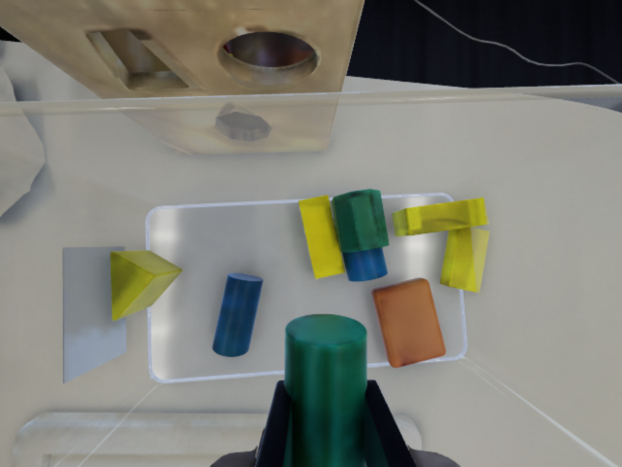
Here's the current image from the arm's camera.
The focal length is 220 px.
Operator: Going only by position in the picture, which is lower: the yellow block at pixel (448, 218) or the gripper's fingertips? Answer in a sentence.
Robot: In the picture, the gripper's fingertips appear lower than the yellow block at pixel (448, 218).
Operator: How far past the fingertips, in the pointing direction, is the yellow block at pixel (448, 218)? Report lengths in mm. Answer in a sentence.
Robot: Depth-wise, along the approach, the yellow block at pixel (448, 218) lies in front of the fingers by 93 millimeters.
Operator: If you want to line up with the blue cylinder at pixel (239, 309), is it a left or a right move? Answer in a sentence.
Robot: From the hand's current position, the blue cylinder at pixel (239, 309) is to the left.
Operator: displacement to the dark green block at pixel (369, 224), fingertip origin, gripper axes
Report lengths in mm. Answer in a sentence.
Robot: The three-part move needed to put the fingertips on the dark green block at pixel (369, 224) is 38 millimeters to the right, 76 millimeters up and 79 millimeters forward.
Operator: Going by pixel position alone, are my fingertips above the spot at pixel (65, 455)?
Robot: Yes.
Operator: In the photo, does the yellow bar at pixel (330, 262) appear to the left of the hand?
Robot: no
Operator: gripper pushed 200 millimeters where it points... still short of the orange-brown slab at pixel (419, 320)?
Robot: no
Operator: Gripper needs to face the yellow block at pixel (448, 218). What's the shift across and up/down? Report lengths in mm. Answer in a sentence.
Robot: The horizontal and vertical correction to target the yellow block at pixel (448, 218) is 106 millimeters to the right and 82 millimeters up.
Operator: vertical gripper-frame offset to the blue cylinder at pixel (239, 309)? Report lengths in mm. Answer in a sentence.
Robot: In the wrist view, the vertical jog that puts the tool tip in line with the blue cylinder at pixel (239, 309) is 10 millimeters up.
